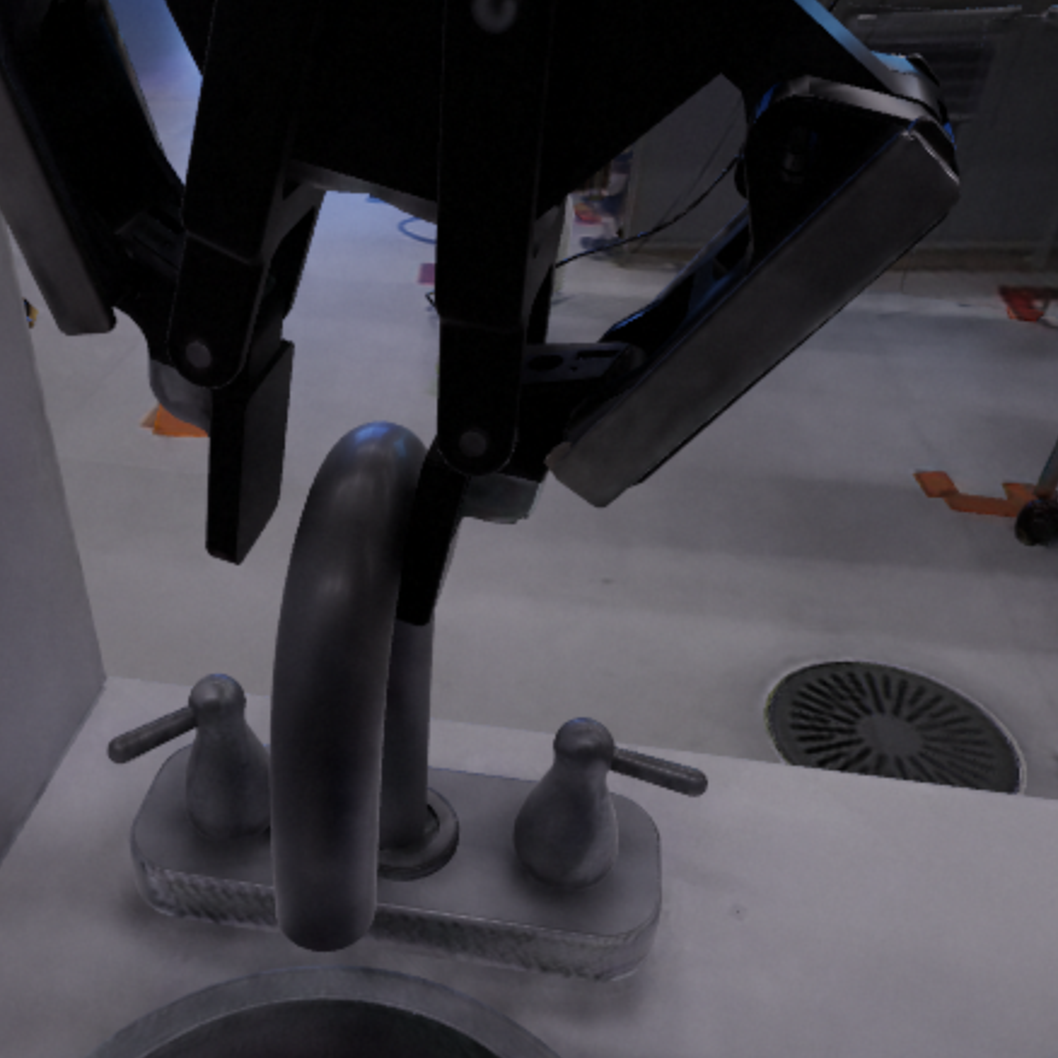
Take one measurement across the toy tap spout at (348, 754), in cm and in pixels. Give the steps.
True span ≈ 9.5 cm
Endpoints: (340, 949), (362, 425)
Span in pixels = √((362 − 340)² + (949 − 425)²) = 524 px
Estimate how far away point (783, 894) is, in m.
0.31
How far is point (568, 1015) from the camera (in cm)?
27.9
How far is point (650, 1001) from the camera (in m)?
0.28
